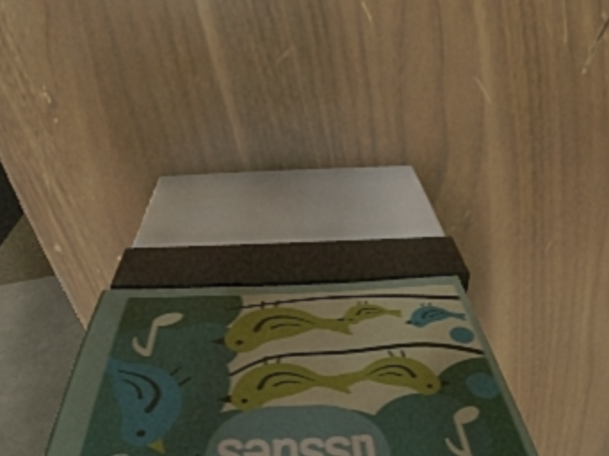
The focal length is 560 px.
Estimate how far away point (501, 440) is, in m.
0.11
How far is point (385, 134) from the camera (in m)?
0.23
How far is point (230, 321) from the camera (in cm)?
15.3
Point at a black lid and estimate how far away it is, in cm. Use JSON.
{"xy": [250, 269], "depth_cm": 17.5}
